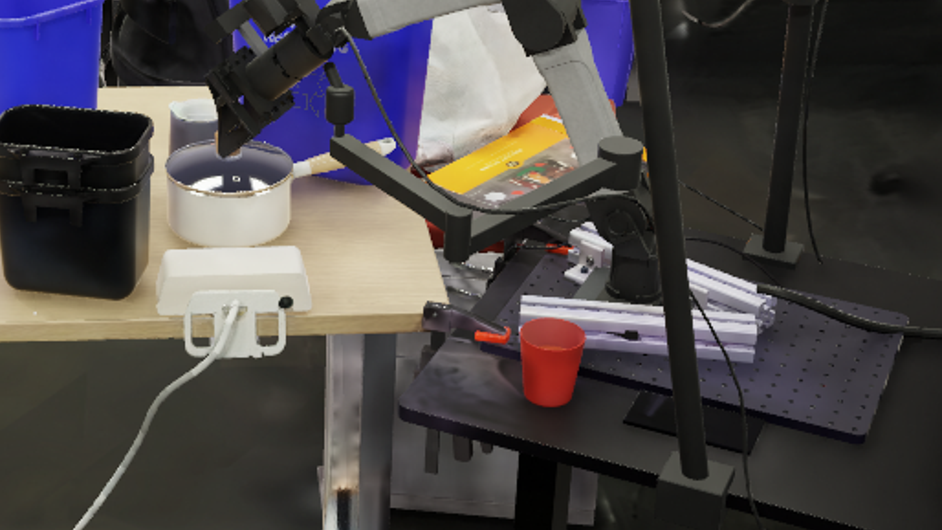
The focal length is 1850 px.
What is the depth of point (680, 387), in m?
1.92
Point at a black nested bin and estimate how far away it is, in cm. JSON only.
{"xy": [65, 160], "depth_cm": 216.3}
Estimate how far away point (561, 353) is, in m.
2.07
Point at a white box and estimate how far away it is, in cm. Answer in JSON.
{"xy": [184, 283], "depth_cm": 222.5}
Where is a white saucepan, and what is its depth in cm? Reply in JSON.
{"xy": [200, 230], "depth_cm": 239.5}
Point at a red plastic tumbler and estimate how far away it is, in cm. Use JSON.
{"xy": [558, 347], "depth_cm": 214.2}
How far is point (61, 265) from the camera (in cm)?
225.1
